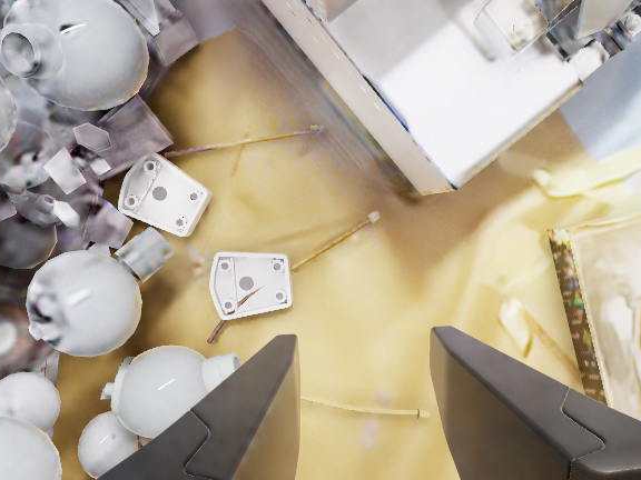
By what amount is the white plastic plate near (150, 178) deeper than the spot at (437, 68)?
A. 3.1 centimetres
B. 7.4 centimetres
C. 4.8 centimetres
B

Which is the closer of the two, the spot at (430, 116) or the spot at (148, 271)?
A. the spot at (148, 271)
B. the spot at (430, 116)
B

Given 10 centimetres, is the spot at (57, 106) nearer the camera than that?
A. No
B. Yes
A

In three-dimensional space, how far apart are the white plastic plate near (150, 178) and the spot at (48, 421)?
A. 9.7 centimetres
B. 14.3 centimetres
A

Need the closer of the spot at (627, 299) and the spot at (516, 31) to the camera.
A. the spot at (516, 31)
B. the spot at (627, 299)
A

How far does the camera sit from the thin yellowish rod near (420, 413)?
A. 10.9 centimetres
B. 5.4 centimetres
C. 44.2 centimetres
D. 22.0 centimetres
D

